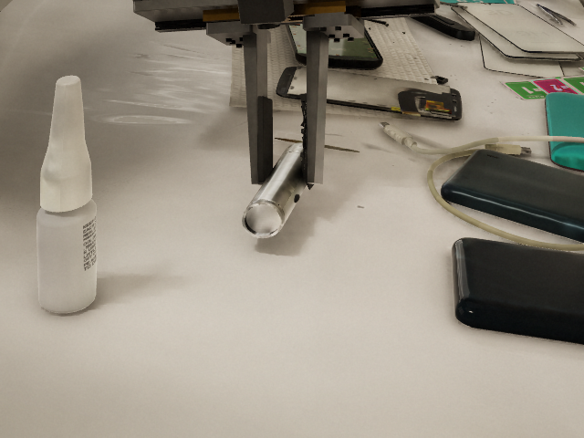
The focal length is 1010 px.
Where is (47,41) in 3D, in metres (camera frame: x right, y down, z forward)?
(-0.191, -0.139, 0.788)

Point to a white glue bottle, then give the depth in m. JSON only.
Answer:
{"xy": [61, 259], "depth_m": 0.441}

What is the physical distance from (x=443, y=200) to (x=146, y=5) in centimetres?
20.4

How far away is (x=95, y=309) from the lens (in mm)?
460

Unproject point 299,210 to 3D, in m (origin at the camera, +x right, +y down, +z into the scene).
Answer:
(0.004, -0.005, 0.571)

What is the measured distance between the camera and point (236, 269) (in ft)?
1.658

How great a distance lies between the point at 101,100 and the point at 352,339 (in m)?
0.310

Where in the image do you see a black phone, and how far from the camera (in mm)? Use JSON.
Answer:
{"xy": [495, 302], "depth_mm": 482}

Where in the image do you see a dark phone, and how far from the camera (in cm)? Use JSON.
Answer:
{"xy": [557, 207], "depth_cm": 58.2}

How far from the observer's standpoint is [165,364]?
1.406 feet

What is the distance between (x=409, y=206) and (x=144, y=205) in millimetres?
154

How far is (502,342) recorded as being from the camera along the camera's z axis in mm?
470

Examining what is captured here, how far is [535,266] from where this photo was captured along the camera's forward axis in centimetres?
51.8

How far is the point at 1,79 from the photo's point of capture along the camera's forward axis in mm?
705

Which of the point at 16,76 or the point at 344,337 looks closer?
the point at 344,337

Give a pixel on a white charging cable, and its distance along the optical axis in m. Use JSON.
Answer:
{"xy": [460, 213], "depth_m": 0.579}

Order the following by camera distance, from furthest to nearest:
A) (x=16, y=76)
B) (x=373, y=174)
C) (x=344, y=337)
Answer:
(x=16, y=76) > (x=373, y=174) > (x=344, y=337)

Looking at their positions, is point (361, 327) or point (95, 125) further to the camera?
point (95, 125)

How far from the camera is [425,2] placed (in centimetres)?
53.7

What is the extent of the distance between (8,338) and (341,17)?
236 millimetres

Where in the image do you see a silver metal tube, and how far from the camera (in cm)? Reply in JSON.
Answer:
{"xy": [276, 211], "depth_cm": 51.0}

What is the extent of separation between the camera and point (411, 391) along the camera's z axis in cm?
42.9
